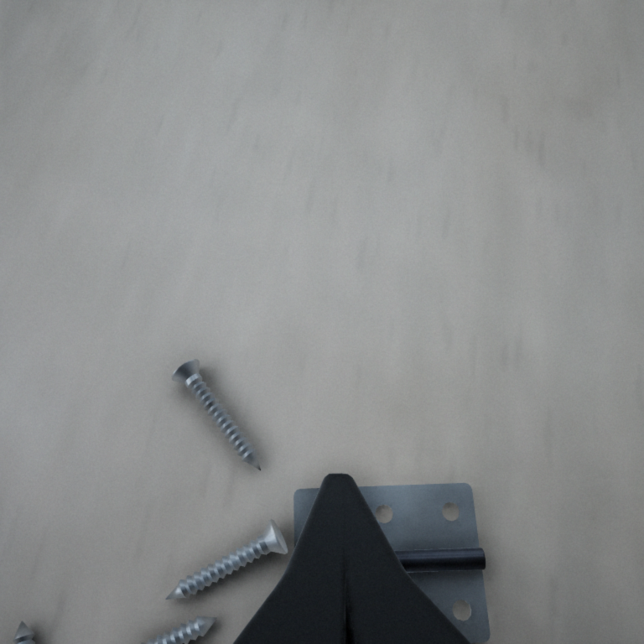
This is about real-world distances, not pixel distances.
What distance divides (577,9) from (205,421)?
6.49 inches

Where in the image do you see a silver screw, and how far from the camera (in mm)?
(225, 565), 115 mm

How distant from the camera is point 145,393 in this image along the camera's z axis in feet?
0.44

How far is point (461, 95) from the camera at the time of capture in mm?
165

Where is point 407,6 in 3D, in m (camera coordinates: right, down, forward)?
(0.027, -0.098, 0.179)

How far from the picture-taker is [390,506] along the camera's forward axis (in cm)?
12.1

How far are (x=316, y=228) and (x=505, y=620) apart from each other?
9.8 centimetres

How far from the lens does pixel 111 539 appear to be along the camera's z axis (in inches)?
4.78

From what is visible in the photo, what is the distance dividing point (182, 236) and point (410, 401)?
0.07 metres

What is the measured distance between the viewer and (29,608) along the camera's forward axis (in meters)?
0.12

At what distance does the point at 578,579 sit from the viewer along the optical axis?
0.381 ft

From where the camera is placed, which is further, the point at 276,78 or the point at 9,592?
the point at 276,78

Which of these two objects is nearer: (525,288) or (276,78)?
(525,288)

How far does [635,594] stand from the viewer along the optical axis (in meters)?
0.12

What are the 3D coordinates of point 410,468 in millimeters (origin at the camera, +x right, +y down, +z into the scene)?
(19, 32, 125)

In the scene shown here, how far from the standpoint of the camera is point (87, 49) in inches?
6.93

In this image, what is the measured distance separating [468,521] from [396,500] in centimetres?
1.5

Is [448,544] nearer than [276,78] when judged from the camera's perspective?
Yes
